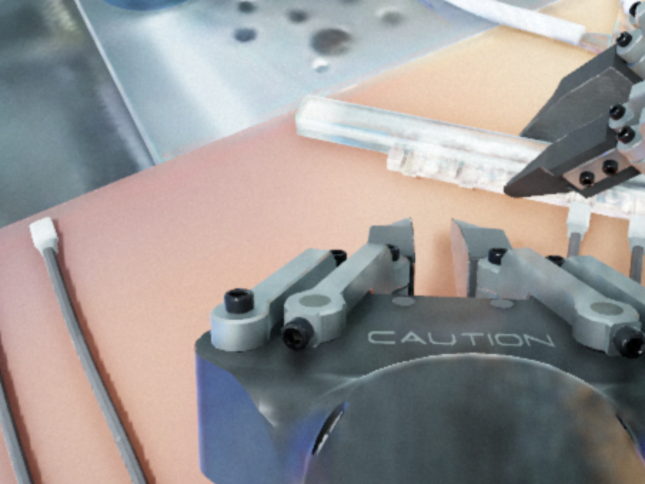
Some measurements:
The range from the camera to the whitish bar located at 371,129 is 28.0 cm.
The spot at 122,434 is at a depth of 22.9 cm.
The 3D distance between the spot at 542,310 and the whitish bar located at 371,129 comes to 15.8 cm.
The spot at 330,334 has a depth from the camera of 12.2 cm.
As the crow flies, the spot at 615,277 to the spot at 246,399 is 7.6 cm.
